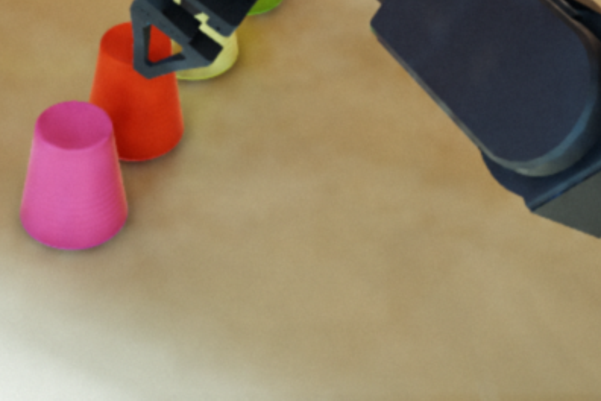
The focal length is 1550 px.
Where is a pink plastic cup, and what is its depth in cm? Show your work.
Location: (67, 181)
Edges: (73, 100), (73, 248)
Apparent size = 248 - 100 = 148 px
Real size: about 10.3 cm
Distance = focal length * real size / apparent size = 1550 * 10.3 / 148 = 107.9 cm
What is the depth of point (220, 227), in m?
1.119
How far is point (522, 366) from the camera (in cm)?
105.0
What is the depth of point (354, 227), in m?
1.135
